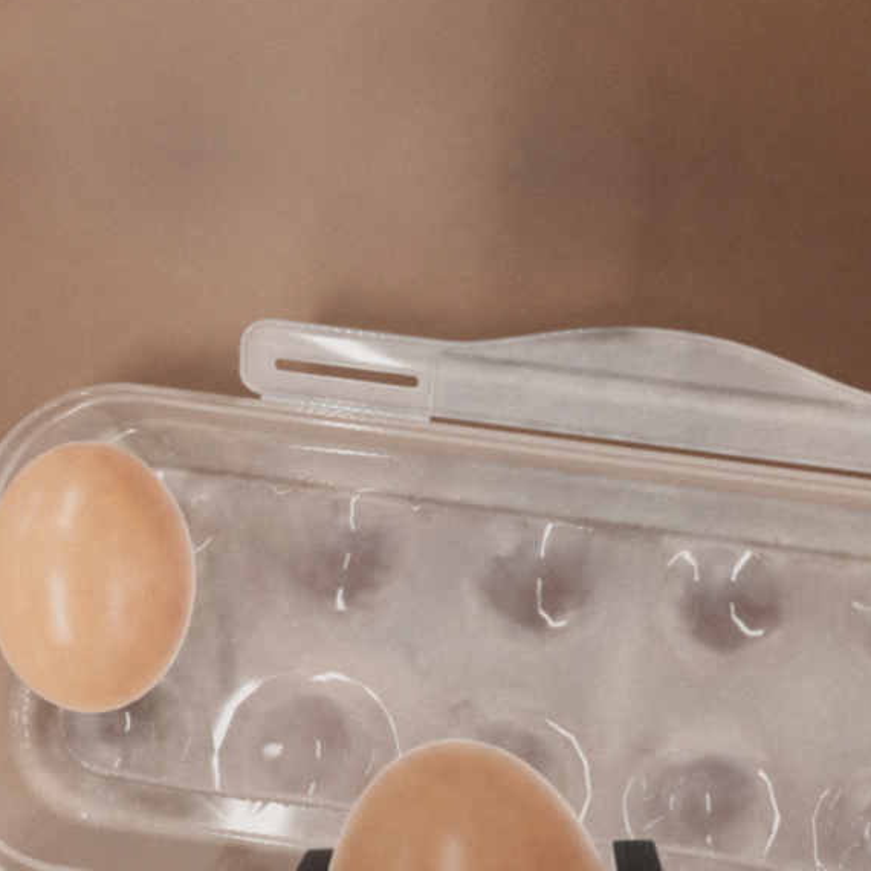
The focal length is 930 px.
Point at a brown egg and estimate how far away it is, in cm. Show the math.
Position in the image: (119, 590)
Endpoints: (89, 440), (89, 711)
Span in pixels = 711 - 440 = 271 px
Actual span ≈ 5.8 cm
Distance = focal length * actual span / span in pixels = 930 * 5.8 / 271 = 19.9 cm
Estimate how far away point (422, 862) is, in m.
0.119
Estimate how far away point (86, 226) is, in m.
0.243
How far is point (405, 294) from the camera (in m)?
0.241
